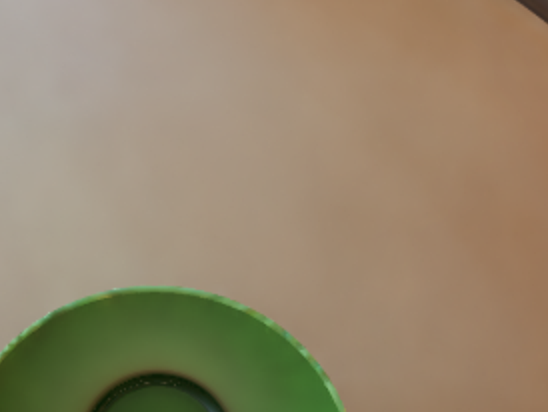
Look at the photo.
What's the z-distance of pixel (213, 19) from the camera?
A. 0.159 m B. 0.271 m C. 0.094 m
B.
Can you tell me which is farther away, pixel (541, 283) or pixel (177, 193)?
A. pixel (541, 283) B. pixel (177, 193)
A.
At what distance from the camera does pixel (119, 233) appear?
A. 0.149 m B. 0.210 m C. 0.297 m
B.
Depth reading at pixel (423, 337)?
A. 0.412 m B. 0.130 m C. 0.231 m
C.
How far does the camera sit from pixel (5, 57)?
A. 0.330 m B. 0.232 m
B.
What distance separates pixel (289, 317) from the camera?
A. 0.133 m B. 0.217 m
B.
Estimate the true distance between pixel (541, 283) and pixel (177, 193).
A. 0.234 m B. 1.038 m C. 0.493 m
A.
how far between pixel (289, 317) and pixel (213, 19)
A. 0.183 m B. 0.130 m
A.
